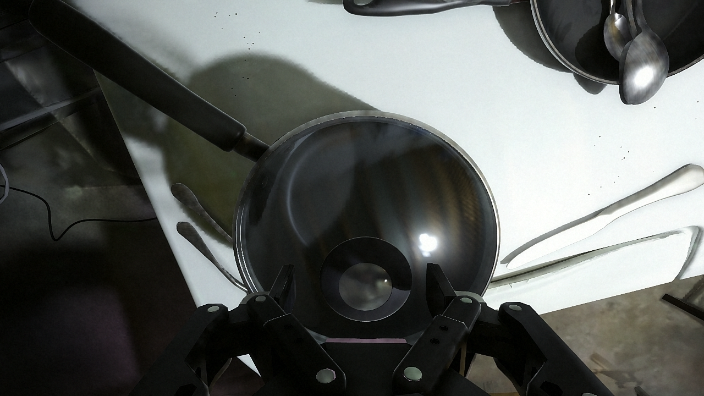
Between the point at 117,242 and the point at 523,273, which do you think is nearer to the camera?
the point at 523,273

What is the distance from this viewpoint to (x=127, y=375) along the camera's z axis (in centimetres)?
151.0

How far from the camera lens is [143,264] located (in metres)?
1.379

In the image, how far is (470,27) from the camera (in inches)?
12.84

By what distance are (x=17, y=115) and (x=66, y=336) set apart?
0.955 metres

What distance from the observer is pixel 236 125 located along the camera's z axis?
23.3cm

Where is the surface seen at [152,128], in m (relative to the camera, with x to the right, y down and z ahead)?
(-0.207, -0.071, 0.348)

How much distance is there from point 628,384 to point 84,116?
252.2cm

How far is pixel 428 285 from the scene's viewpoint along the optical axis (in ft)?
0.606

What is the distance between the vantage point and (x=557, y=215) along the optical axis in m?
0.372

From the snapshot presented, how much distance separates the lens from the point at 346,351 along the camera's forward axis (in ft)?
0.393

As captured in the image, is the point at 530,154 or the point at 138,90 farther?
the point at 530,154

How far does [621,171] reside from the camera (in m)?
0.361

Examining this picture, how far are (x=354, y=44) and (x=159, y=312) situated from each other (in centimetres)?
151.5

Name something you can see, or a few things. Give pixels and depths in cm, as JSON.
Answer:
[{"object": "white appliance", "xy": [605, 274], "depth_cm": 43.4}, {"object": "silver fork", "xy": [178, 192], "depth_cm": 36.1}, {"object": "black saucepan", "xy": [179, 103], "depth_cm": 22.1}, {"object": "large silver spoon", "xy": [641, 80], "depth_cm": 29.5}, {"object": "silver knife", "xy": [573, 235], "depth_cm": 37.1}]

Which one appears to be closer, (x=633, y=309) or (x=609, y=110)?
(x=609, y=110)

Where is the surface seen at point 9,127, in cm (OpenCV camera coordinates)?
(-124.5, -25.7, 122.5)

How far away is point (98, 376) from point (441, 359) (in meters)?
1.973
